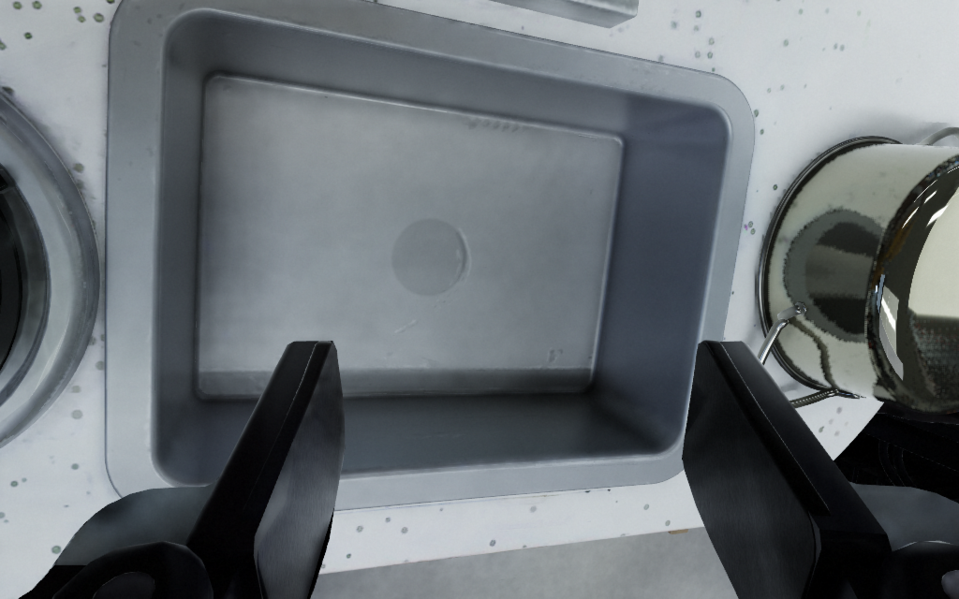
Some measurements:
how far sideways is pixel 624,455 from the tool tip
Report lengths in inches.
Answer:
right by 2.4
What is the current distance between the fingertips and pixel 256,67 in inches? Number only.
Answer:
8.5
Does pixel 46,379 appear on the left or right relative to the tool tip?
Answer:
left
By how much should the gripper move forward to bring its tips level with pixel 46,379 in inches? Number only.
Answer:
3.3
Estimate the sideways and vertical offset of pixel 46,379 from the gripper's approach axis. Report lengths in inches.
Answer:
left by 5.4, down by 2.1
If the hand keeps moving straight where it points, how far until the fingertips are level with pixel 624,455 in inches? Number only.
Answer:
6.1
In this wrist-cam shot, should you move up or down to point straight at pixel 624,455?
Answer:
down
